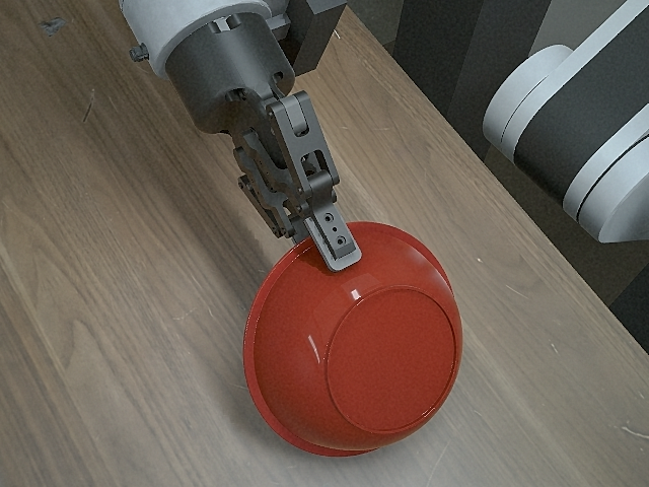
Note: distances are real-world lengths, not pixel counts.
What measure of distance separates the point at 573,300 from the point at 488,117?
0.410 metres

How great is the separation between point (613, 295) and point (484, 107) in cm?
64.4

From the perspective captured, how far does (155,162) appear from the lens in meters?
0.664

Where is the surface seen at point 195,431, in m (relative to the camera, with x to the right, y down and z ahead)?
(-0.091, 0.133, 0.550)

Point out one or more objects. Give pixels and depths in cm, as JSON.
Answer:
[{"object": "bowl", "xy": [358, 322], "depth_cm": 47.5}]

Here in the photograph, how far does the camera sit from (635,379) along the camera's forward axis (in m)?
0.596

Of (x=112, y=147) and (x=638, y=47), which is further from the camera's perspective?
(x=638, y=47)

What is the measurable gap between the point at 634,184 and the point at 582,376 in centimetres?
34.8

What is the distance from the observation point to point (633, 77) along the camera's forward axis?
890 millimetres

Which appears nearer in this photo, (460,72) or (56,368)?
(56,368)

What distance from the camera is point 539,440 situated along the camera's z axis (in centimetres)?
56.6

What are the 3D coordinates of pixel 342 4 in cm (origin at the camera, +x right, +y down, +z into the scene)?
(1.1, -15.3, 49.9)

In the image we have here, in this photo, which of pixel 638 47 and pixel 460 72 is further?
pixel 460 72

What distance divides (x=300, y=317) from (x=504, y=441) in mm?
196

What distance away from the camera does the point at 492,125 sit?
0.982 m

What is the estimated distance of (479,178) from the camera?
26.84 inches

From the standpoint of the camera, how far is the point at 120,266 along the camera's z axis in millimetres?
612

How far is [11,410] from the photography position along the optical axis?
54.8 cm
